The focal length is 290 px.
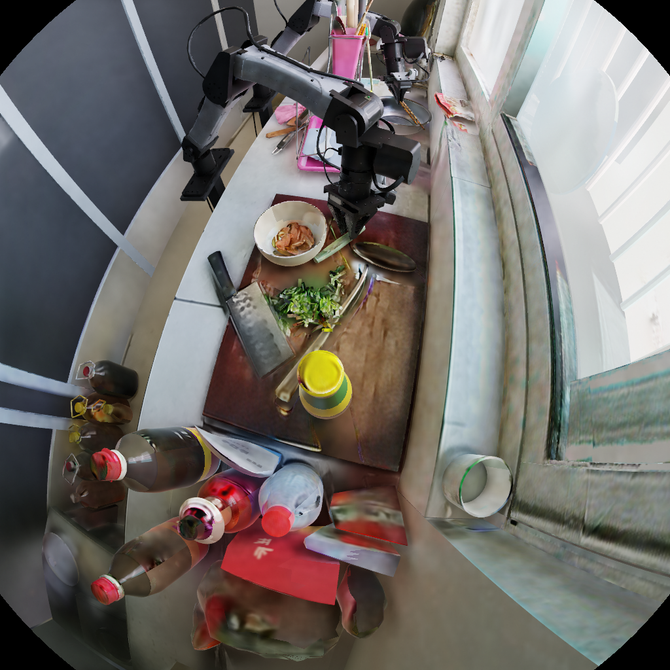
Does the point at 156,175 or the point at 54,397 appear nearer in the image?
the point at 54,397

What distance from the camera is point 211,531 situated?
243 millimetres

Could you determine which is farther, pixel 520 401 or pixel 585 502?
pixel 520 401

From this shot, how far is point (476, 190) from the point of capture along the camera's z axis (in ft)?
1.510

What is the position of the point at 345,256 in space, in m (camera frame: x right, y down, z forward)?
(0.022, -0.159, 0.580)

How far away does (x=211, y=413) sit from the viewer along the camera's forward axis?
0.485m

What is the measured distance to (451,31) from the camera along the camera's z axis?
0.612 meters

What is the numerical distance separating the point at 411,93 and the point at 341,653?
5.573 feet

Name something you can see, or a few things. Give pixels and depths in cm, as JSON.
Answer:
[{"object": "black handled cleaver", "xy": [265, 332], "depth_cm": 52.9}, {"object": "metal ladle", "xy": [362, 250], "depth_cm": 57.7}, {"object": "translucent bottle", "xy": [304, 500], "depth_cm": 31.5}, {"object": "sauce bottle", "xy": [139, 557], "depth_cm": 25.1}]

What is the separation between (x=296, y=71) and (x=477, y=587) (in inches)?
24.18

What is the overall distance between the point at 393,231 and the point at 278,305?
29.6 cm

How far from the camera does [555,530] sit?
0.163 meters

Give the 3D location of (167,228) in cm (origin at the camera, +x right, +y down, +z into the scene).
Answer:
(-100.7, -63.8, 147.3)

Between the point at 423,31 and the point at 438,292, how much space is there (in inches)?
51.91

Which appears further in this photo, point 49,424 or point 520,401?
point 49,424

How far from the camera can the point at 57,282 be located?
2.622 ft

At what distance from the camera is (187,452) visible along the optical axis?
0.355m

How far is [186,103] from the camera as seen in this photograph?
1206 millimetres
